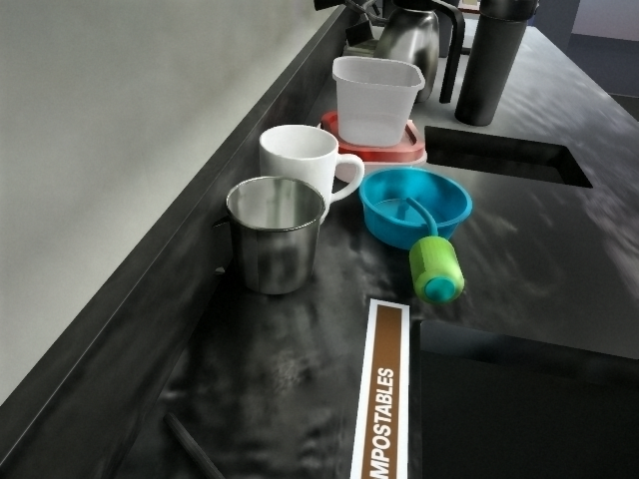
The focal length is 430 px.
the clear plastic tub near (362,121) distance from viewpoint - 49.3cm
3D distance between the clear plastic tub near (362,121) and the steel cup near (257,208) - 17.8cm
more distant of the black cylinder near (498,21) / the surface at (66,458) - The black cylinder near (498,21)
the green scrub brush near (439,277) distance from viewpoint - 32.6cm
